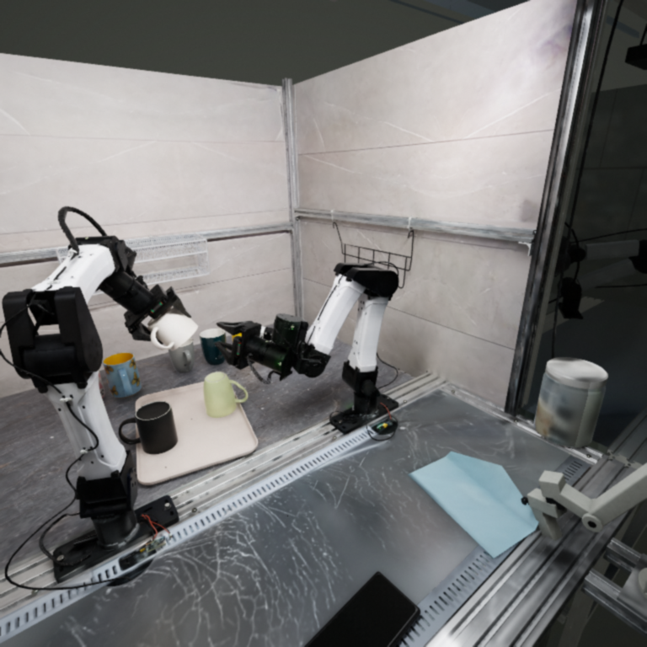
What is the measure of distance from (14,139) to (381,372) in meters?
1.250

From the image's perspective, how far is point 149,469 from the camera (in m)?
0.853

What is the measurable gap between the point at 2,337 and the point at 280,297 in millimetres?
977

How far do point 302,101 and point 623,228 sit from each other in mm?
1542

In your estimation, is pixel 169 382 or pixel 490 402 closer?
pixel 490 402

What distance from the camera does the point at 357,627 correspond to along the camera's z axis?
21.07 inches

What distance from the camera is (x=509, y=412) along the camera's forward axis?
1018 millimetres

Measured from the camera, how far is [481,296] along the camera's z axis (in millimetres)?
1023

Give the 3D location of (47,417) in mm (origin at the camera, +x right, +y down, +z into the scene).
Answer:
(-772, 263, 1057)

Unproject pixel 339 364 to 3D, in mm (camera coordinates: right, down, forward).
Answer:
(57, 141, 1306)

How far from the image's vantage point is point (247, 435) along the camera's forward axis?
954 millimetres

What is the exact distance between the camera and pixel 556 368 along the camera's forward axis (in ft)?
2.857

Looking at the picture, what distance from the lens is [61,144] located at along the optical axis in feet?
3.599

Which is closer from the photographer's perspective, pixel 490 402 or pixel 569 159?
pixel 569 159

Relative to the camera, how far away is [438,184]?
104.7cm

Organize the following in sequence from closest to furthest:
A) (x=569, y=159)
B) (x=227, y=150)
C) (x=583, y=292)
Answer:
(x=569, y=159), (x=227, y=150), (x=583, y=292)

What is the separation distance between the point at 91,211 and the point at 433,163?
1049 mm

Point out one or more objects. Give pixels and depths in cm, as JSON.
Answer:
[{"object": "jar", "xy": [580, 382], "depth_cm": 82.1}, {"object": "black mug", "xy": [150, 414], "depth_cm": 88.8}, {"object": "light blue folded paper", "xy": [462, 481], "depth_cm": 79.4}, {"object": "light green mug", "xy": [221, 391], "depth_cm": 100.6}]
